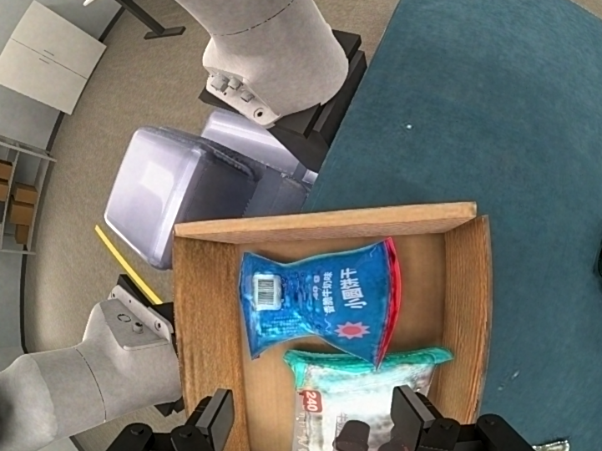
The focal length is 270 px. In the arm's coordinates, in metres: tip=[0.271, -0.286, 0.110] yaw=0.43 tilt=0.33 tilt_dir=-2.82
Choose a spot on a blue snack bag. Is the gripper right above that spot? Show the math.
Blue snack bag: at (334, 305)
Spot straight below the gripper: (346, 343)
Offset right in the image: about -0.010 m
Offset up in the image: about 0.036 m
Image right, in the arm's axes = (cos(yaw), sin(yaw)) = (cos(0.43), sin(0.43)) = (0.909, 0.417)
Image up, in the arm's axes = (-sin(yaw), cos(yaw)) = (-0.417, 0.909)
Move = offset right * image right + offset up * image up = -0.010 * (0.909, 0.417) + 0.036 * (-0.417, 0.909) = (-0.024, 0.029) m
Target = tip + move = (0.271, -0.286) + (-0.024, 0.029) = (0.247, -0.257) m
Distance to move = sqrt((-0.024)^2 + 0.029^2) = 0.038 m
Lined up (within 0.02 m)? 0.038 >= 0.02, so no
